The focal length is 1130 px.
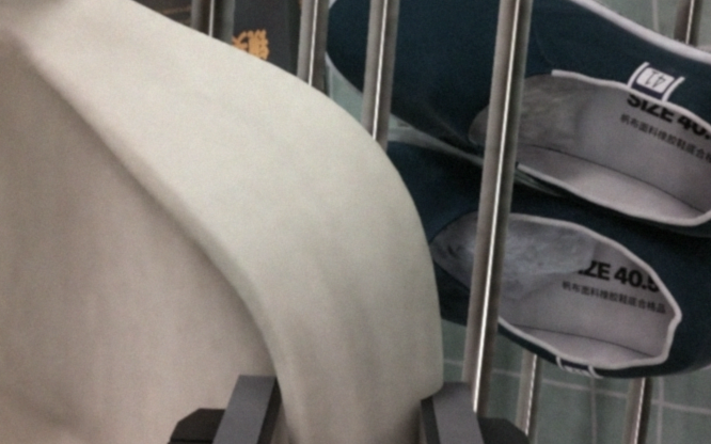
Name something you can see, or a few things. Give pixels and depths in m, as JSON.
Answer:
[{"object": "navy canvas shoe", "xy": [584, 100], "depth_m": 0.521}]

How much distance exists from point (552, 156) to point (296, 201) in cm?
39.9

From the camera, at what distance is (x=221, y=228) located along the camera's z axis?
144 millimetres

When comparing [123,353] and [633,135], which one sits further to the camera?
[633,135]

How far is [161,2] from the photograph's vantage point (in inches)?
31.91

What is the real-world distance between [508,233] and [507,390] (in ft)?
0.62

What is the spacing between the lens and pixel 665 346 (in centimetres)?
45.5

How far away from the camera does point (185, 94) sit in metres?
0.17

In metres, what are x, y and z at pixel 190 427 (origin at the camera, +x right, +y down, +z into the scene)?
(-0.021, 0.026, 0.145)

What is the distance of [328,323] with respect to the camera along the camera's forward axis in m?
0.14

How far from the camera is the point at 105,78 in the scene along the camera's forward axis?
0.19 m

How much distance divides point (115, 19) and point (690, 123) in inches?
13.56

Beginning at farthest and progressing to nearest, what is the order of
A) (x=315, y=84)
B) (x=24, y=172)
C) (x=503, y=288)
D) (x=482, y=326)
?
(x=503, y=288), (x=315, y=84), (x=482, y=326), (x=24, y=172)

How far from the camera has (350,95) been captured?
74.8 centimetres

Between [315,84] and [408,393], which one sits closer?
[408,393]

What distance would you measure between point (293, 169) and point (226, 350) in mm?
36

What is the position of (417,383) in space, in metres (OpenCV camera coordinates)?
(0.008, 0.021, 0.145)

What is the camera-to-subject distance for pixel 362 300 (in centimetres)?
14.2
